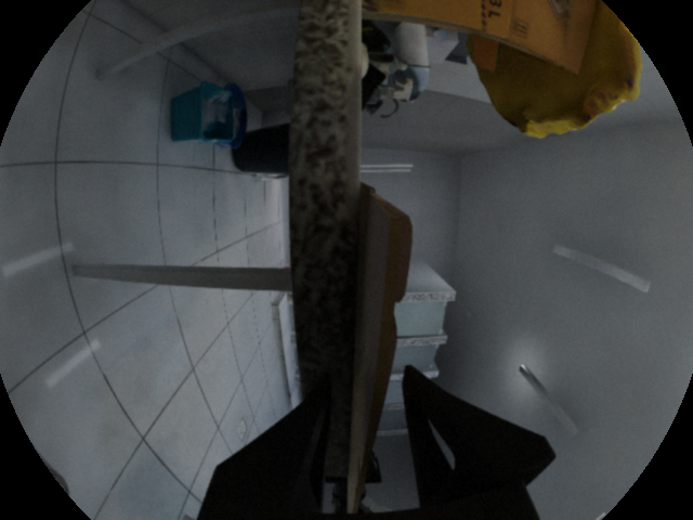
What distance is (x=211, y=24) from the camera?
0.31 m

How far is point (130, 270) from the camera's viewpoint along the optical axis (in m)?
0.37

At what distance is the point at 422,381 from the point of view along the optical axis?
86 millimetres

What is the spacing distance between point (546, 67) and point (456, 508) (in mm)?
609

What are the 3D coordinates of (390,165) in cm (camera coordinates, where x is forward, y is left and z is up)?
(174.6, -32.4, 69.9)

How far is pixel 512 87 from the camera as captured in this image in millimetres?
342

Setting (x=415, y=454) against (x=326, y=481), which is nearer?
(x=415, y=454)

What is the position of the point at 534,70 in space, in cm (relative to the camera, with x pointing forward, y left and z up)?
(29.9, -37.7, 37.9)

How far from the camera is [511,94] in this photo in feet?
1.13

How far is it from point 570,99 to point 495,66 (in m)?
0.20

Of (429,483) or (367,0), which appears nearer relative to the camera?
(429,483)

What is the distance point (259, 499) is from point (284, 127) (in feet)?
5.12

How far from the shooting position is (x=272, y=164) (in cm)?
136.9

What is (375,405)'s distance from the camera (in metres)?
0.07

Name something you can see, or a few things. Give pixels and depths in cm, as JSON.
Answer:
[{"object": "cardboard box", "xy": [485, 49], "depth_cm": 23.8}, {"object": "teal plastic bin", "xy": [192, 100], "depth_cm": 68.8}]

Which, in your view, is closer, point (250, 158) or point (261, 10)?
point (261, 10)

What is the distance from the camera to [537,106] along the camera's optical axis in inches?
12.03

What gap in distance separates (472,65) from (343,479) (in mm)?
1592
